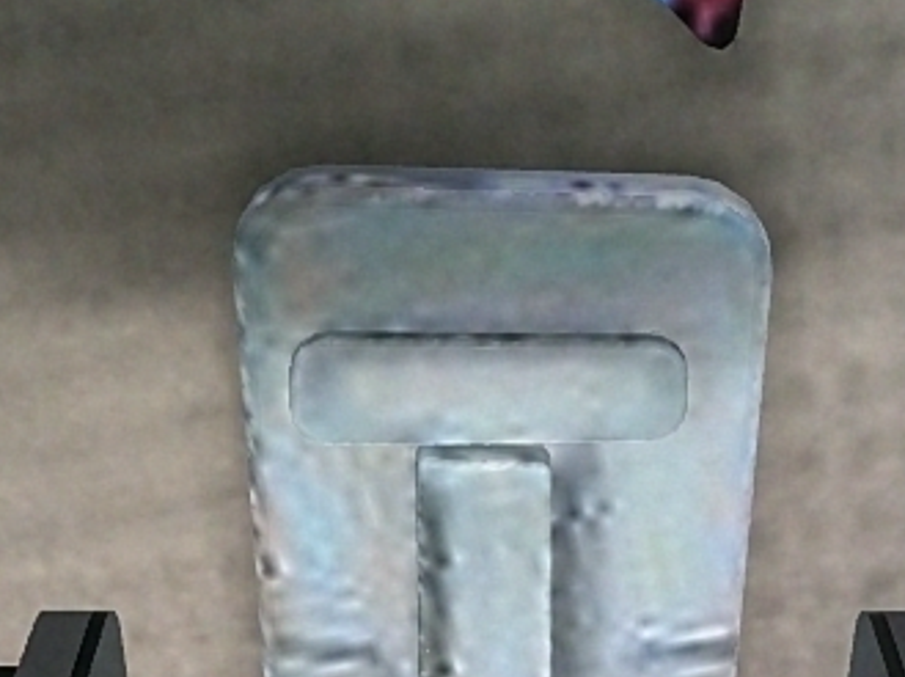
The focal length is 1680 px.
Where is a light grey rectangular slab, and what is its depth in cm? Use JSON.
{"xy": [394, 348], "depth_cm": 20.7}
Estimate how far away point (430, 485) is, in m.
0.215
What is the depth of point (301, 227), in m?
0.202
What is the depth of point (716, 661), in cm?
23.6
